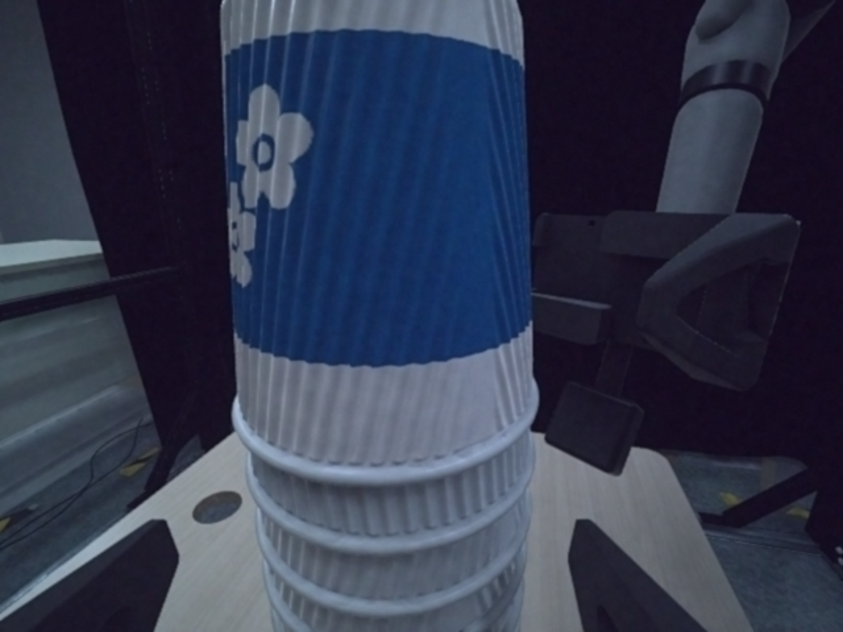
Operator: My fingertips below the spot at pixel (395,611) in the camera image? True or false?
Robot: False.
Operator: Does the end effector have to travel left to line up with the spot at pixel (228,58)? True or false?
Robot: True.
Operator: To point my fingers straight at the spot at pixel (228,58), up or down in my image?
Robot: Up.
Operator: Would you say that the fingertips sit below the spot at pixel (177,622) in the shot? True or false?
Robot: False.
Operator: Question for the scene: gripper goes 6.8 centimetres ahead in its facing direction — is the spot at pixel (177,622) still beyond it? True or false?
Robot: True.
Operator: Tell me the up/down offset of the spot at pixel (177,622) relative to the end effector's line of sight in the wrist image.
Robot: Down by 28.1 centimetres.
